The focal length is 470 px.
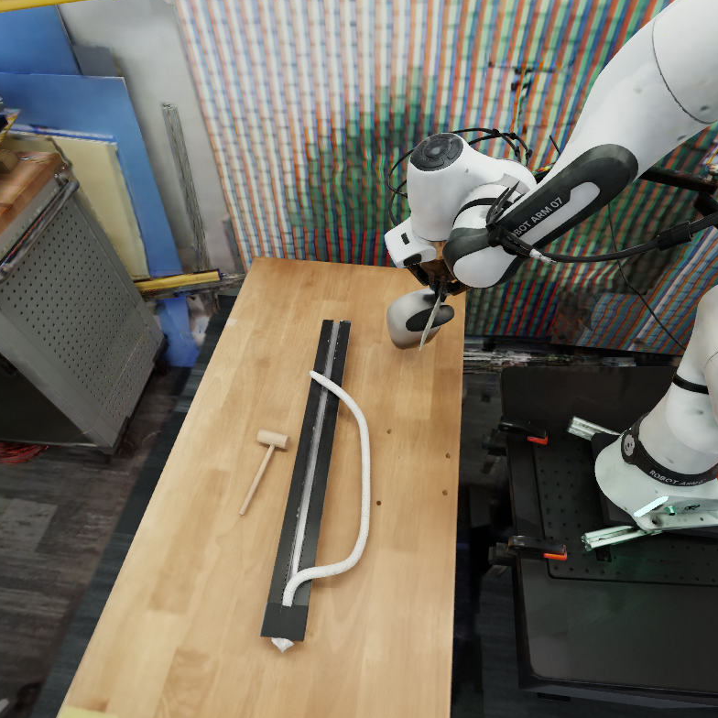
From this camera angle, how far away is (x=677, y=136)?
1.471 feet

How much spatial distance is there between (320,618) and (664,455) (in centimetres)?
60.3

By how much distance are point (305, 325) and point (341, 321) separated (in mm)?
120

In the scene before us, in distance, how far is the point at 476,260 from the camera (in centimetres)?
60.4

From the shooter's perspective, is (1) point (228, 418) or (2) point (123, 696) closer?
(2) point (123, 696)

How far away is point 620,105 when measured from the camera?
446 mm

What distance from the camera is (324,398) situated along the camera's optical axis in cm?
99.7

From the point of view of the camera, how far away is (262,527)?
2.884ft

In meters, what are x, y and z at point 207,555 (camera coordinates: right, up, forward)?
(-0.278, -0.360, 0.850)

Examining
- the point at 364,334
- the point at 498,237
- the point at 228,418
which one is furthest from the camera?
the point at 364,334

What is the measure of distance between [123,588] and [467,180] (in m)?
0.873

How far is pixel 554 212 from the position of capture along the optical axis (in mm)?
520

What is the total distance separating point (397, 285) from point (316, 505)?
25.92 inches

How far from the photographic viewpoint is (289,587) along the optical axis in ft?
2.443

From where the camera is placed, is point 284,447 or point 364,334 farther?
point 364,334

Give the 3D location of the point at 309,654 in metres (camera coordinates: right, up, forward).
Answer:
(-0.081, -0.482, 0.746)

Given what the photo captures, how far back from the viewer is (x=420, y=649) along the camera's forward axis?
2.439 feet
